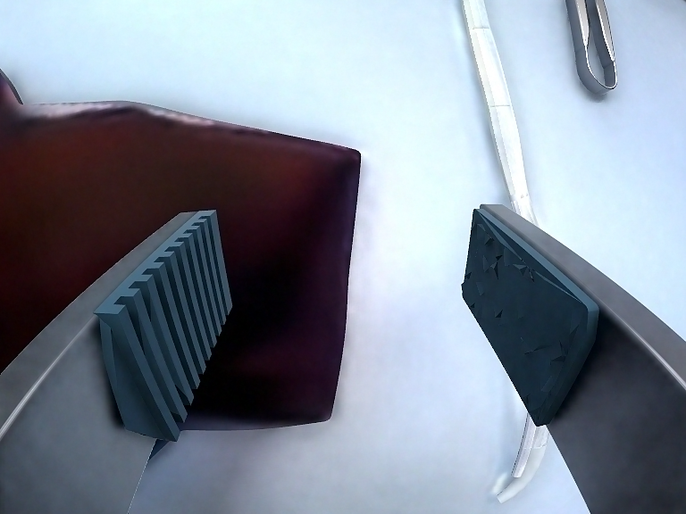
> How far apart, point to point, are the white cord near (511,170) and the small thread clippers near (610,82)? I need it in centimeters. Format: JSON
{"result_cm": 8.4}
> What's the z-distance of the small thread clippers near (610,82) from the camera? I need it in centimeters. Format: JSON
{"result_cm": 11.7}
> I need to know: is the white cord near (511,170) over 8 centimetres from the camera? Format: JSON
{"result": true}
> How far back from the lens is the spot at pixel (290,391)? I need it in centimeters. Format: JSON
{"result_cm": 11.6}
> what depth is the spot at pixel (599,22) at
I need it in centimeters. Format: JSON
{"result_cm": 11.2}
